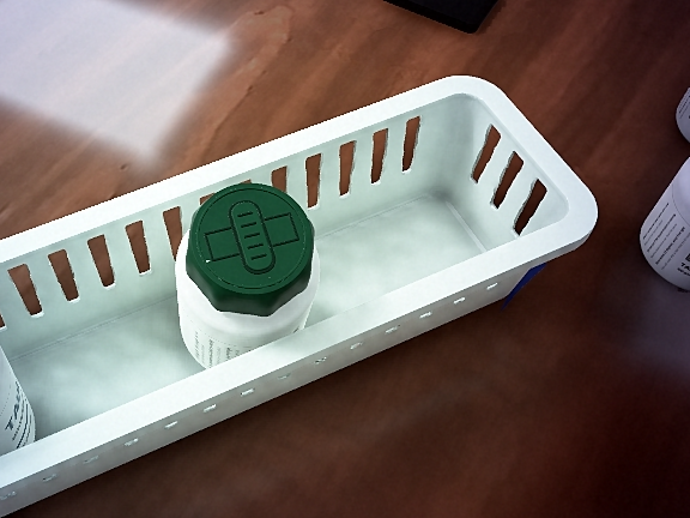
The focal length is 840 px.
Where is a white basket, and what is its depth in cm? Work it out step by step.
Pixel: (131, 349)
Endpoints: (141, 189), (225, 419)
Size in pixels = √((225 − 141)² + (419 − 189)²) = 245 px
True size ≈ 8.3 cm
Depth = focal length × true size / size in pixels = 840 × 8.3 / 245 = 28.5 cm
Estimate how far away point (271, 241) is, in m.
0.238
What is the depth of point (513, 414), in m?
0.296
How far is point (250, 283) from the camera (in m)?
0.233
